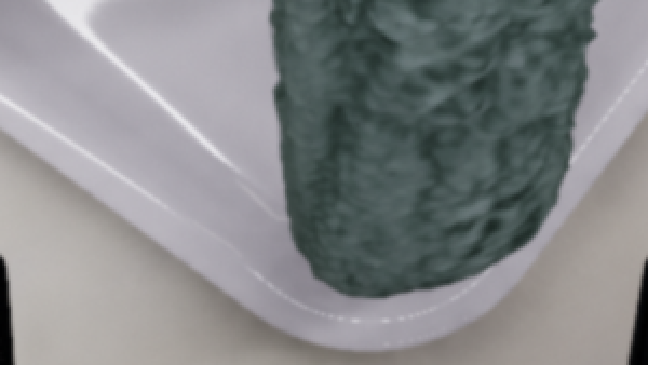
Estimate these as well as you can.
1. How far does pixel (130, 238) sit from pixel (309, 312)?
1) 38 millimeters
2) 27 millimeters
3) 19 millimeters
1
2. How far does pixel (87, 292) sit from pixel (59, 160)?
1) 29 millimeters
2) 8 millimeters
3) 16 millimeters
1
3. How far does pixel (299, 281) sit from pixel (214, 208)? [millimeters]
19 millimeters.
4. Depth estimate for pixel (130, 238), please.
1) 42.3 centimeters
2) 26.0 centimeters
2
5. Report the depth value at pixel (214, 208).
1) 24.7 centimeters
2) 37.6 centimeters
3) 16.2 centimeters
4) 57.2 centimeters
1
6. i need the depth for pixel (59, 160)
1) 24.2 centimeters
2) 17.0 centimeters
1
